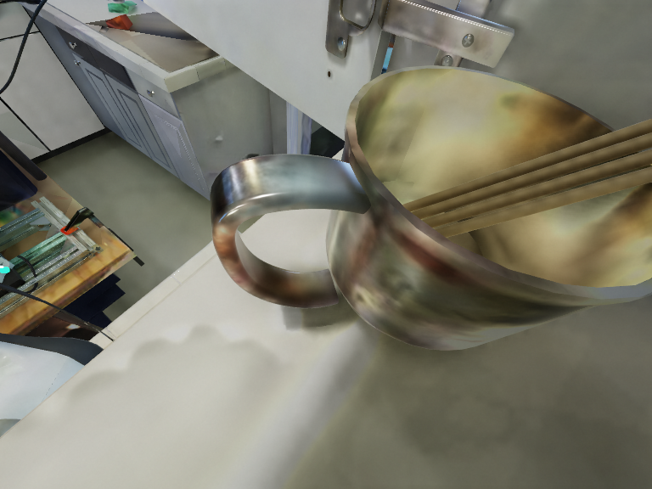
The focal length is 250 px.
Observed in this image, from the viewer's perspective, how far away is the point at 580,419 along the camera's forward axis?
0.356 feet

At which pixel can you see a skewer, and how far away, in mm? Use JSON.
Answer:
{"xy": [585, 160], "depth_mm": 76}

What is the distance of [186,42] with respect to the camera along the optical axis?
1.234 meters

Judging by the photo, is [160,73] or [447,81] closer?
[447,81]

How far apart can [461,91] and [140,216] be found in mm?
2140

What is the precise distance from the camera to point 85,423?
90mm

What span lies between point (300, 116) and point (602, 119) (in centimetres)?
166.2

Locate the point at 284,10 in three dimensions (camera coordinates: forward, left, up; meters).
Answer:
(0.191, 0.031, 0.176)

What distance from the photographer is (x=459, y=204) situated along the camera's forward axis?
0.092 metres

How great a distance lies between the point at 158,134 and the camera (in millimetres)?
1514

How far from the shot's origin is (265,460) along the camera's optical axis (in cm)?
9.0

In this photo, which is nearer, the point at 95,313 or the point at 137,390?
the point at 137,390

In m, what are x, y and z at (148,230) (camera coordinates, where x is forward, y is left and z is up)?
(1.708, 1.189, 0.094)

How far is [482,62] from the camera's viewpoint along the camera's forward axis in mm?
134

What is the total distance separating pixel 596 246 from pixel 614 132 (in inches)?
1.35

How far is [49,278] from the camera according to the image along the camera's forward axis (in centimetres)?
67.9

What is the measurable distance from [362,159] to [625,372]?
169mm

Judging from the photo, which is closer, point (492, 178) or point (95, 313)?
point (492, 178)
